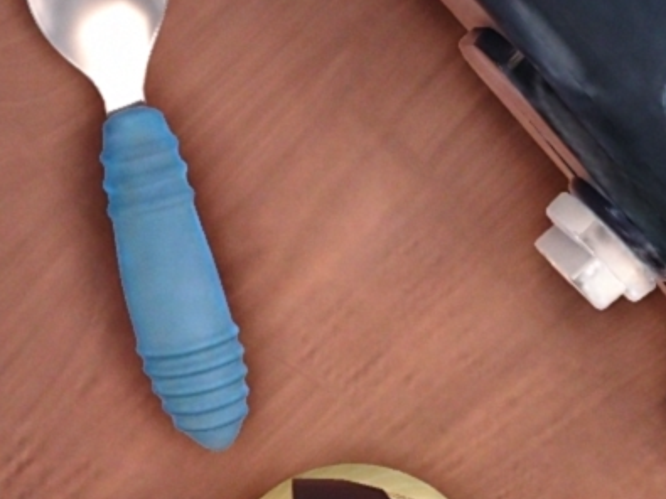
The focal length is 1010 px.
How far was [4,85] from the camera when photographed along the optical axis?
0.224 meters

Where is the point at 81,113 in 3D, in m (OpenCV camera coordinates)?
(-0.057, -0.031, 0.226)

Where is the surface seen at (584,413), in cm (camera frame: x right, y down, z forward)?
(5.9, 3.9, 24.7)

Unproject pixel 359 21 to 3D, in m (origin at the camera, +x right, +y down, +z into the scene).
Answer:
(0.006, -0.050, 0.224)

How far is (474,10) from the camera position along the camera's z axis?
0.648 ft

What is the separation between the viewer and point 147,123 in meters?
0.216

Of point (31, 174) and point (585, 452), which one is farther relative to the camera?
point (585, 452)

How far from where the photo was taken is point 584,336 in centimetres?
24.2

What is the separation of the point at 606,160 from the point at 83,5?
0.374 ft

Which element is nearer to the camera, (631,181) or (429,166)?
(631,181)

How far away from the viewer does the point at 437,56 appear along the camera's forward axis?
0.227 meters

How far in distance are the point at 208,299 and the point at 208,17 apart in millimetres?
62

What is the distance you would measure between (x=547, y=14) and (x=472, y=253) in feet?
0.228

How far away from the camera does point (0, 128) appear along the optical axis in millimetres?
226

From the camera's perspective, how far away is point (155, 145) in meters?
0.215

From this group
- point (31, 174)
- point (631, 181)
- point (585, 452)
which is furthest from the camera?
point (585, 452)

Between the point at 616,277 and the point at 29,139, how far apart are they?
0.130m

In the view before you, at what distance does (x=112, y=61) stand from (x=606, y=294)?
4.51 inches

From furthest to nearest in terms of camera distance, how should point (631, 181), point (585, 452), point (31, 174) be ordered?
point (585, 452) → point (31, 174) → point (631, 181)

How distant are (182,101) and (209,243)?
33mm

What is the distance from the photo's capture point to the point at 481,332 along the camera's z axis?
0.241m

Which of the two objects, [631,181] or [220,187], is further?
[220,187]

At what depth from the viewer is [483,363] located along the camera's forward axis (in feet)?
0.797
